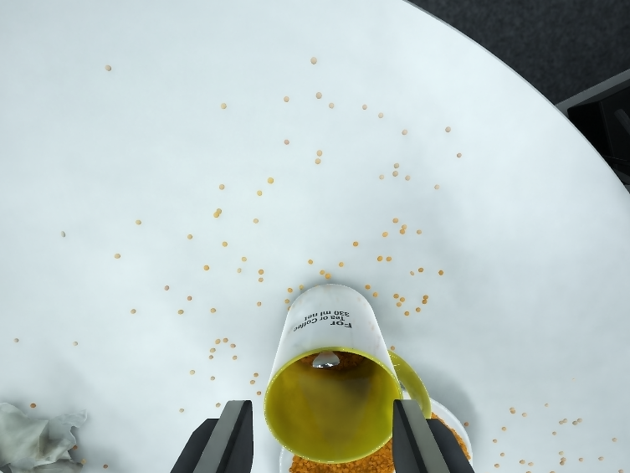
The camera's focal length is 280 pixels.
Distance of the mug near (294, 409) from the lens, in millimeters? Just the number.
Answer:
200
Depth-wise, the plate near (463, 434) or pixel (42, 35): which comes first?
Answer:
pixel (42, 35)
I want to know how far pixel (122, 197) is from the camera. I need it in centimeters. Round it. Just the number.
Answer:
24
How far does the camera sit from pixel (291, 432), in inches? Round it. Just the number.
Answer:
7
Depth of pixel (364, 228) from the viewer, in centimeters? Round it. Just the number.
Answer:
24
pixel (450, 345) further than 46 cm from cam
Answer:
no
